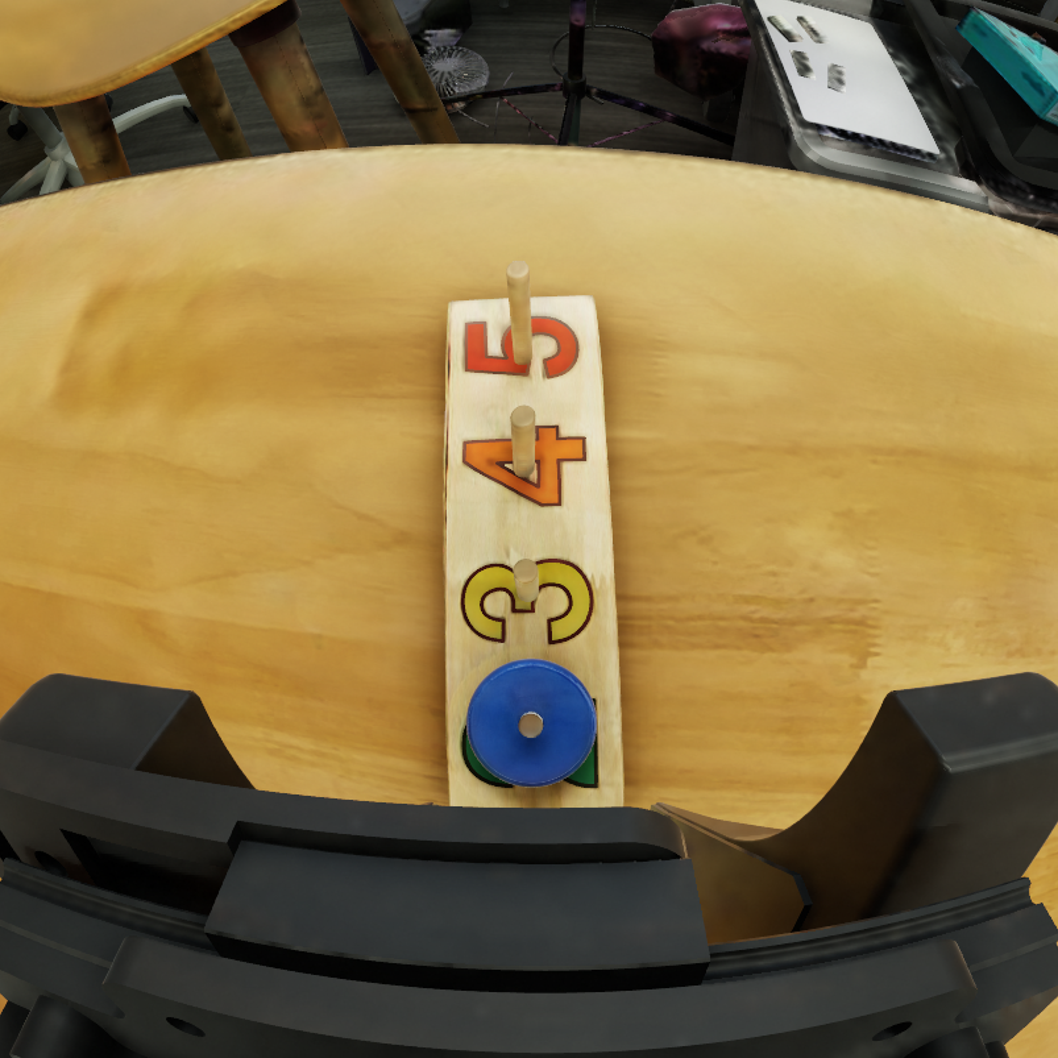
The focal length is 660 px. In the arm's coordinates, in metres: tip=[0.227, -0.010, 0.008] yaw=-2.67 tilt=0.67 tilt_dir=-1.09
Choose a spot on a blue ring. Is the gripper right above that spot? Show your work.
Blue ring: pixel (514, 684)
Going straight down, the gripper lands at: (546, 793)
Gap right in the picture ≈ -0.010 m
Gap up in the picture ≈ 0.034 m
Picture right, in the arm's axes = (cos(yaw), sin(yaw)) = (cos(-2.67), sin(-2.67)) = (-0.891, -0.454)
Picture up, in the arm's axes = (-sin(yaw), cos(yaw)) = (0.454, -0.891)
Move = gap right · picture right + gap up · picture up = -0.010 · (-0.891, -0.454) + 0.034 · (0.454, -0.891) = (0.024, -0.026) m
New position = tip + move = (0.227, -0.010) + (0.024, -0.026) = (0.251, -0.036) m
Distance to move = √(0.024² + (-0.026)²) = 0.035 m
Lined up (within 0.02 m)? 0.035 ≥ 0.02, so no
